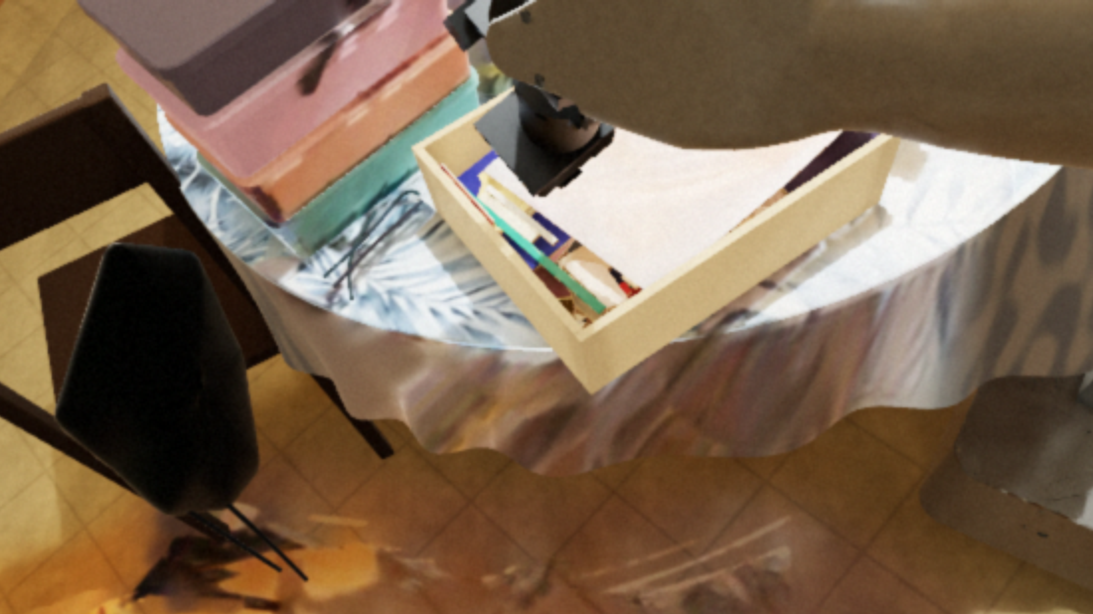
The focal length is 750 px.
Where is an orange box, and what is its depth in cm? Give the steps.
Location: (324, 171)
Edge pixels: (261, 210), (470, 66)
Size in pixels = sqrt((470 - 261)^2 + (210 - 66)^2) = 254 px
Physical size: about 26.2 cm
Depth = focal length * physical size / size in pixels = 750 * 26.2 / 254 = 77.4 cm
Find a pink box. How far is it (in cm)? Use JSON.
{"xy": [400, 46], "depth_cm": 70.6}
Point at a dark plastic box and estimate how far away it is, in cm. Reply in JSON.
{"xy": [195, 88], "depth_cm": 59.9}
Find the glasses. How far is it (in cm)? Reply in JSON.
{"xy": [408, 217], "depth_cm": 79.2}
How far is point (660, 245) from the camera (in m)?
0.628
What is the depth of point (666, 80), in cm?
31.7
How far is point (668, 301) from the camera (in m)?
0.611
